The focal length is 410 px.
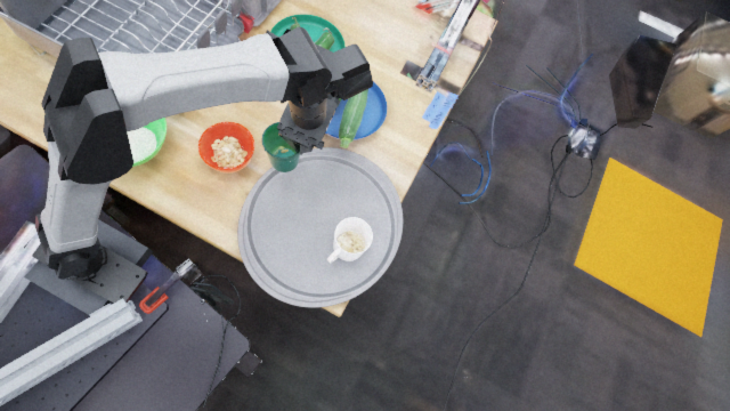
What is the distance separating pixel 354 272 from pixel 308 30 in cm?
61.7

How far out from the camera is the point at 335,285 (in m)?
0.828

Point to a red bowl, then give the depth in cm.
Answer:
(238, 131), 87.7 cm

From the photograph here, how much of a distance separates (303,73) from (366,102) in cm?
48.1

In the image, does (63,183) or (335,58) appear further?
(335,58)

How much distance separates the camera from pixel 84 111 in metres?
0.380

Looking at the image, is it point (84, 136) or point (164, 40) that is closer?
point (84, 136)

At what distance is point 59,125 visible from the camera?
0.421 metres

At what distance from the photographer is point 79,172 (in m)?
0.429

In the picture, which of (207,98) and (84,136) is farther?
(207,98)

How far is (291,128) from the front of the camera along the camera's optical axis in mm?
668

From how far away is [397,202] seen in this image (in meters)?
0.900

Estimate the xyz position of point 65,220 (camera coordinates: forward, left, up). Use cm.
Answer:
(53.3, 38.7, -2.0)

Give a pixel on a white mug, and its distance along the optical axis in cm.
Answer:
(355, 225), 83.0 cm

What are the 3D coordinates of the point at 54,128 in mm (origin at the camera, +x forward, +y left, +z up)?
(425, 320, 79)

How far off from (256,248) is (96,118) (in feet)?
1.593

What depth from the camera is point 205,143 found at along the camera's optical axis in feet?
2.807

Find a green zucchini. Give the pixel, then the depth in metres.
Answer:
[357, 107], 0.922 metres

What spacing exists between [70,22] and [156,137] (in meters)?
0.328

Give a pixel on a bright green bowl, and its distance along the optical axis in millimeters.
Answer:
(161, 127), 849 millimeters

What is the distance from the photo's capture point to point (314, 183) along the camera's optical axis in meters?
0.896
